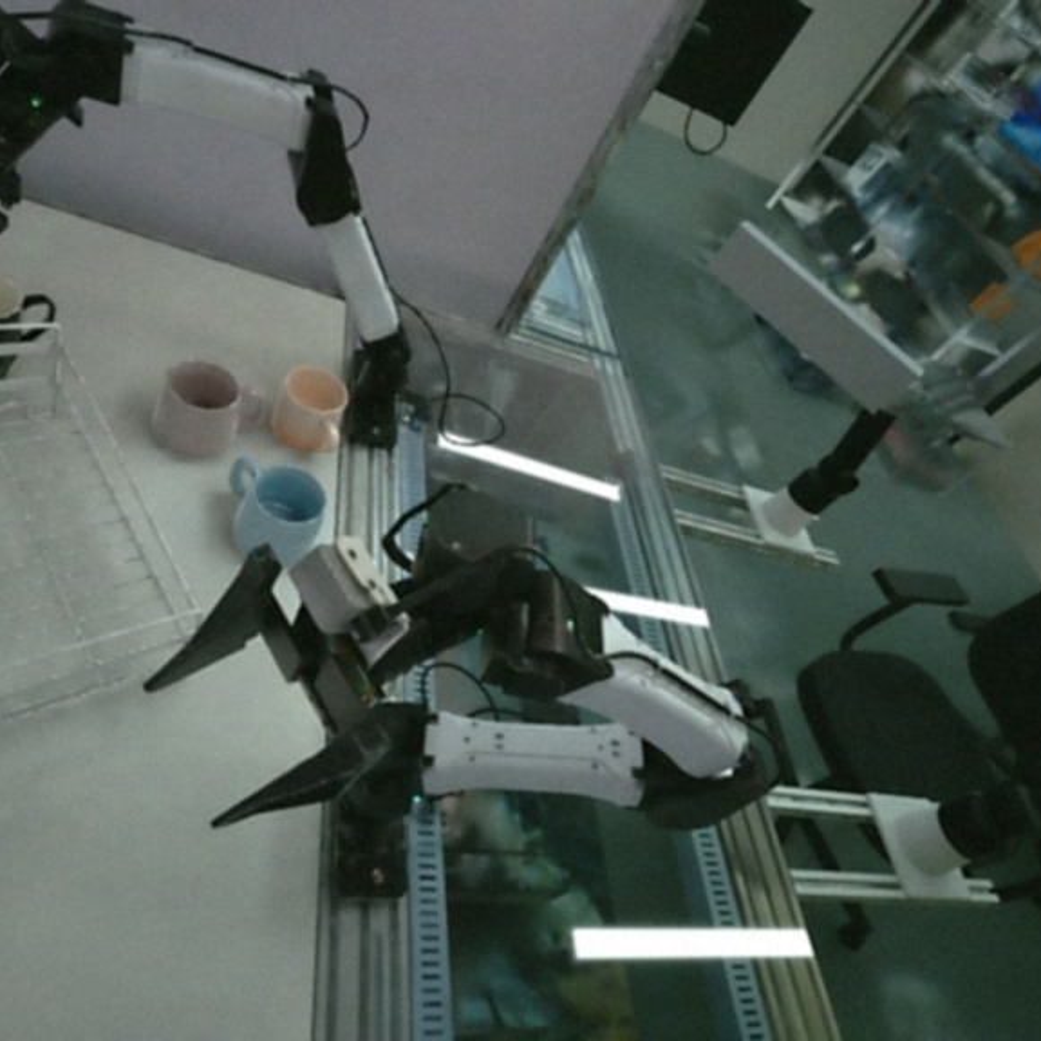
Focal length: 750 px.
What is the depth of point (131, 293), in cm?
110.7
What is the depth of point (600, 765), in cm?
65.7
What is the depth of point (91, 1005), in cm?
60.3
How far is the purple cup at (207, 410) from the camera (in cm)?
96.9
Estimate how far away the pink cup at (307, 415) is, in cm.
103.8
